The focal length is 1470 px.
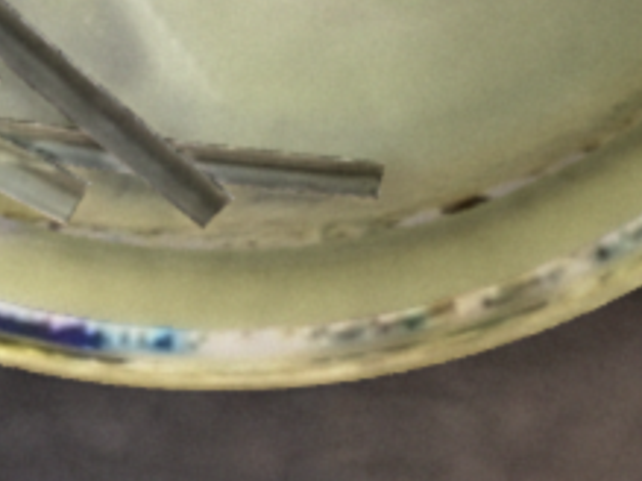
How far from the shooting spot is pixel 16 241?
114 millimetres

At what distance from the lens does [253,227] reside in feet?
0.38

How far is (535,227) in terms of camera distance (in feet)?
0.37

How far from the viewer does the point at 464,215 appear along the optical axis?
11.5 cm

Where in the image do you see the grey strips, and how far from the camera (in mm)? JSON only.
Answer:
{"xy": [335, 180], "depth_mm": 112}

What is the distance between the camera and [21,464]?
0.430 feet

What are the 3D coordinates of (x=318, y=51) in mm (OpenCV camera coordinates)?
(0, -14, 108)

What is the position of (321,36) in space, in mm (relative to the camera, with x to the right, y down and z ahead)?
(0, -15, 107)

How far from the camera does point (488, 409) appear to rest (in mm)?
128

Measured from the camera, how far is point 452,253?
113 mm

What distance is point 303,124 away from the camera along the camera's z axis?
0.11 meters
